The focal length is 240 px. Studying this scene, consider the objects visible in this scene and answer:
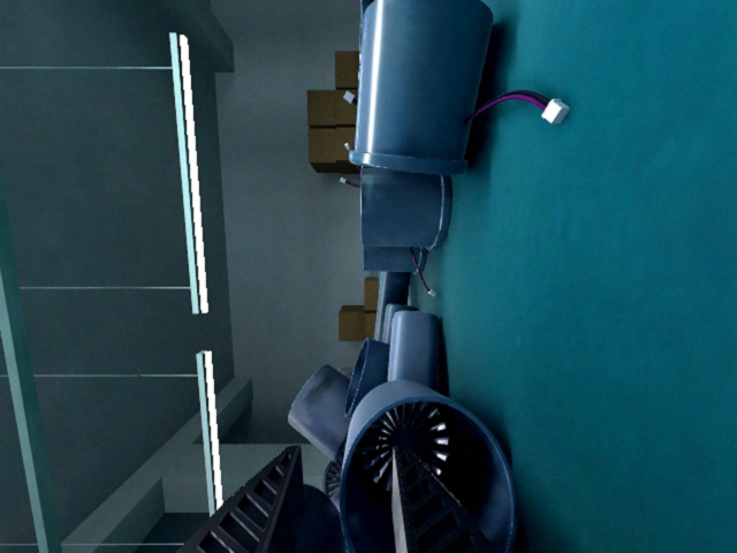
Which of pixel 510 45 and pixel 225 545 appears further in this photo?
pixel 510 45

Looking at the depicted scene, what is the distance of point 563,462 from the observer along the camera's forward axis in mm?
62

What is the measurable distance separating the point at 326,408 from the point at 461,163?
201 mm

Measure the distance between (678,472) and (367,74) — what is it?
0.139m

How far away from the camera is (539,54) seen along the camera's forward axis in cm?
7.1

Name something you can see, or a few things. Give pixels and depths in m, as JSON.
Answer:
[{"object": "gray housing", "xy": [319, 393], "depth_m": 0.206}]

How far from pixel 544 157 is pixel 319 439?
230 mm

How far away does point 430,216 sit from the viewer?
14.8cm

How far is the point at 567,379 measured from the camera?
2.41 inches

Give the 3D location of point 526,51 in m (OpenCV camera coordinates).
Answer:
(0.051, -0.072, 0.077)

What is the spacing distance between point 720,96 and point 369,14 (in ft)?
0.350

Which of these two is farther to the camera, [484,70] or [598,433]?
[484,70]

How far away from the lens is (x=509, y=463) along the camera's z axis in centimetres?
8.6

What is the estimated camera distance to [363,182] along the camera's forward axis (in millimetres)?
148

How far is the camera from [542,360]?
7.0 cm

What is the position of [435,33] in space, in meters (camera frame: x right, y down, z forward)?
(0.023, -0.084, 0.083)

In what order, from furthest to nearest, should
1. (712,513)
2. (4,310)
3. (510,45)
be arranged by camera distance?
(4,310), (510,45), (712,513)

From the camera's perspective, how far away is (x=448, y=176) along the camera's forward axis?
0.145 m
